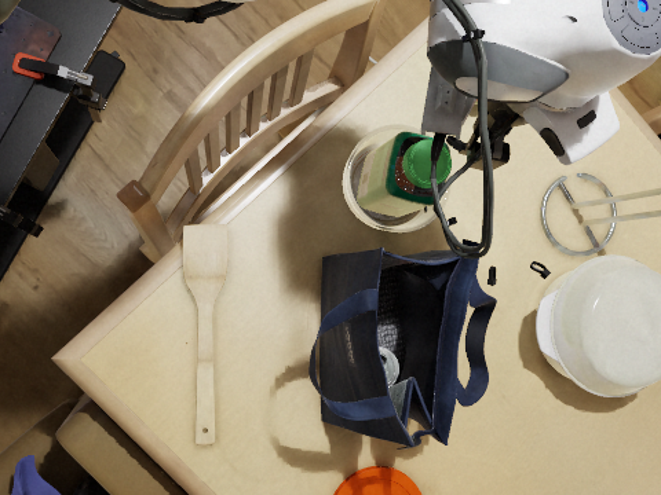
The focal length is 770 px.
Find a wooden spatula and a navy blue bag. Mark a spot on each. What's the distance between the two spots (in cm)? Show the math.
Wooden spatula: at (208, 283), depth ≈ 105.5 cm
Navy blue bag: at (389, 310), depth ≈ 112.2 cm
Gap across the image ≈ 25.4 cm
Depth gap = 112.2 - 105.5 = 6.7 cm
Distance = √(gap across the image² + depth gap²) = √(25.4² + 6.7²) = 26.3 cm
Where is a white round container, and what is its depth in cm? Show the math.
Location: (634, 330)
Edge pixels: (585, 261), (648, 386)
Size in the image = √((648 - 585)² + (386 - 261)²) = 140 px
Physical size ≈ 19.3 cm
Depth = focal length · physical size / size in the image = 770 · 19.3 / 140 = 106.2 cm
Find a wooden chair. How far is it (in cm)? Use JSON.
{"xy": [354, 17], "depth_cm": 107.0}
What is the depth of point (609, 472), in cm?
119.9
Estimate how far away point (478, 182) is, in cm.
117.3
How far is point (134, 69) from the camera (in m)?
1.816
